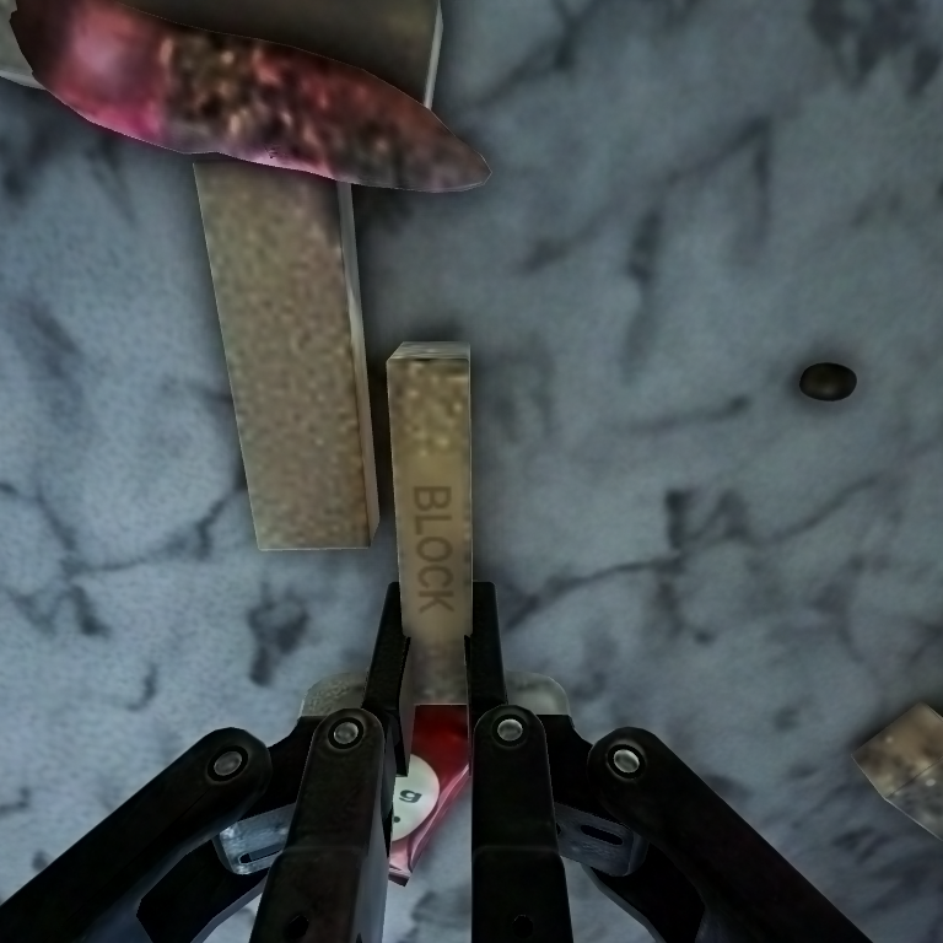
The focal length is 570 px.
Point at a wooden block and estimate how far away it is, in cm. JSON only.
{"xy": [419, 419], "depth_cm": 10.3}
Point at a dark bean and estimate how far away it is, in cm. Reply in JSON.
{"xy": [834, 376], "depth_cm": 12.1}
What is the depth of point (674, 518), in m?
0.14
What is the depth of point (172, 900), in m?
0.09
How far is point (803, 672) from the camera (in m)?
0.15
